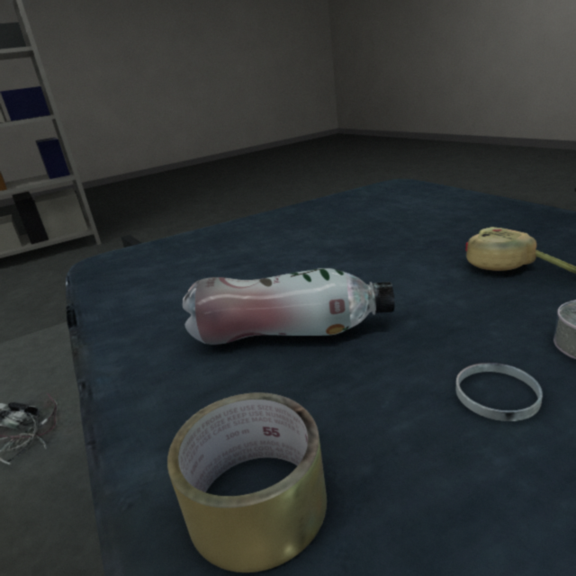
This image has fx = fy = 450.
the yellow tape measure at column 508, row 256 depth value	0.511 m.
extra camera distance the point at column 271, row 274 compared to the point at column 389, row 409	0.268 m.
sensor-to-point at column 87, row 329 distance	0.545 m.
